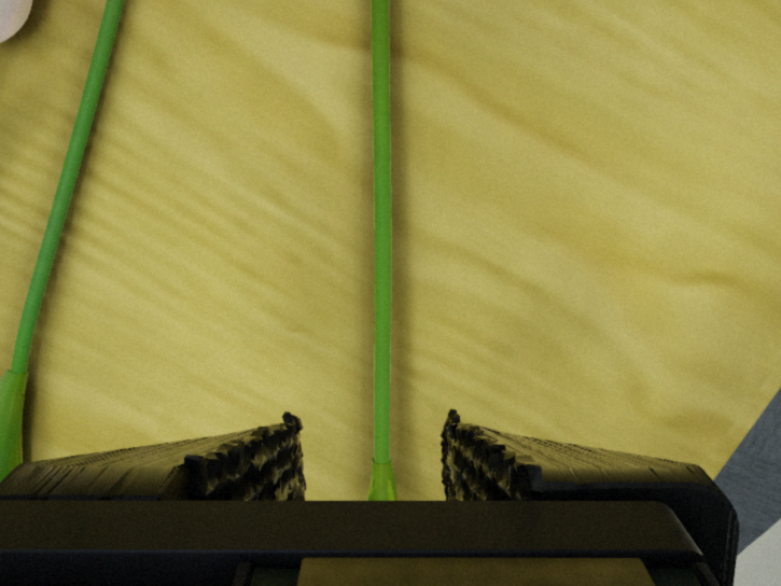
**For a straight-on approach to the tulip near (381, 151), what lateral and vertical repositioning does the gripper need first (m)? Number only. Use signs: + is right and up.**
[+0.001, +0.058]

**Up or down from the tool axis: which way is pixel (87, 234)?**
up

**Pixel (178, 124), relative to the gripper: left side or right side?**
left

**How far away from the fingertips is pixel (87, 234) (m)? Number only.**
0.136

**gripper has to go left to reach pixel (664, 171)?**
No

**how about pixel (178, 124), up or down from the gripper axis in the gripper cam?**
up

